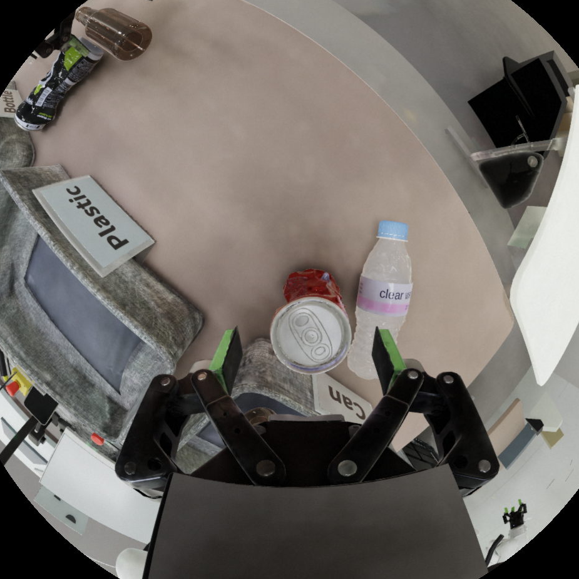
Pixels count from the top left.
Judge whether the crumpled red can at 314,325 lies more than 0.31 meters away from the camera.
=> No.
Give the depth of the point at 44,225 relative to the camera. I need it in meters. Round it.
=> The depth is 0.12 meters.
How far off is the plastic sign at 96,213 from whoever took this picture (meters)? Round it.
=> Roughly 0.17 meters.
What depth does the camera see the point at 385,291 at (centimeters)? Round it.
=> Somewhere near 21 centimeters.
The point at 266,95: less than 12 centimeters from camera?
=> No.
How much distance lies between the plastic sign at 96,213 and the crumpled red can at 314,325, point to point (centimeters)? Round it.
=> Best guess: 22 centimeters.
